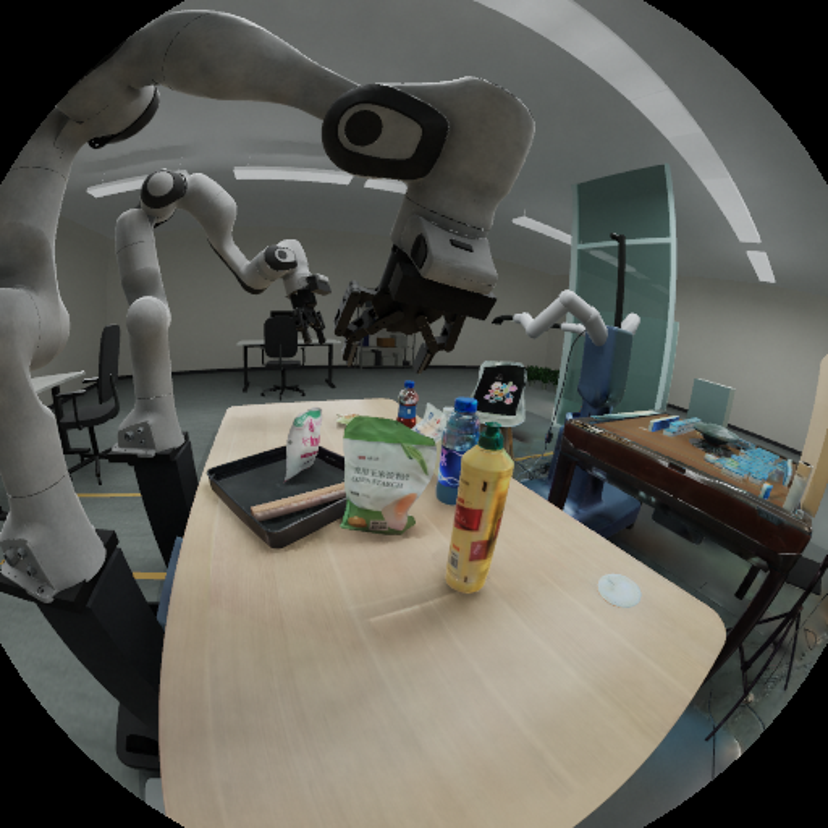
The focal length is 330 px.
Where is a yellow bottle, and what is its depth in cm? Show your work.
Location: (482, 529)
Edge pixels: (454, 516), (501, 523)
Apparent size = √((501 - 454)² + (523 - 516)²) = 48 px
Physical size ≈ 5.6 cm
Distance from the camera = focal length · physical size / apparent size = 330 · 5.6 / 48 = 38.5 cm
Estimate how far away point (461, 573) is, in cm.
37.7
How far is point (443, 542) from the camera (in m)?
0.498
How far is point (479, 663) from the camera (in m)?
0.277
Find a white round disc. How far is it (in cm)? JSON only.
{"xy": [623, 595], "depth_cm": 35.4}
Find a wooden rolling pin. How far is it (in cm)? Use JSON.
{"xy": [256, 511], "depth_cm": 47.7}
